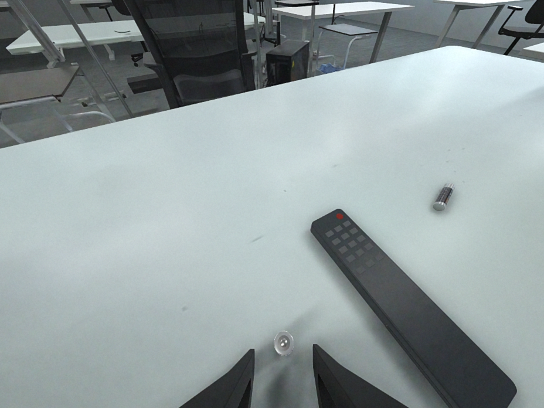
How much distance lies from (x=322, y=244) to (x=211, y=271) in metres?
0.102

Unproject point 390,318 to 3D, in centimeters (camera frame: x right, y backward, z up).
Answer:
(8.3, -12.1, -7.8)

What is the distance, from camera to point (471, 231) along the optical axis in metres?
0.172

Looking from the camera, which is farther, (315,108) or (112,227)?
(315,108)

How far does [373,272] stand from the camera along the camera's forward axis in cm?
14.0

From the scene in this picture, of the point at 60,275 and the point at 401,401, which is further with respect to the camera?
the point at 60,275

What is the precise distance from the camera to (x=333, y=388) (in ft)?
0.239

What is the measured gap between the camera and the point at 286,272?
15.7cm

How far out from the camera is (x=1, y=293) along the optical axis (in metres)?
0.160

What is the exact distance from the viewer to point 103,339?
0.136 metres

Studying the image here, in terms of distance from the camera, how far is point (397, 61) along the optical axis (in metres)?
0.517

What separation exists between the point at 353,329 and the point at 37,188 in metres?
0.376

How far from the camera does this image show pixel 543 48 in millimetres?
874

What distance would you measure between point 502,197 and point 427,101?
263mm

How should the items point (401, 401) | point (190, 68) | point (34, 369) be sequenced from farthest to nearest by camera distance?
1. point (190, 68)
2. point (34, 369)
3. point (401, 401)

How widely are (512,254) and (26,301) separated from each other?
0.419 m

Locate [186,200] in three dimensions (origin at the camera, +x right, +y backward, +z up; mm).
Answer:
(-96, -215, 5)
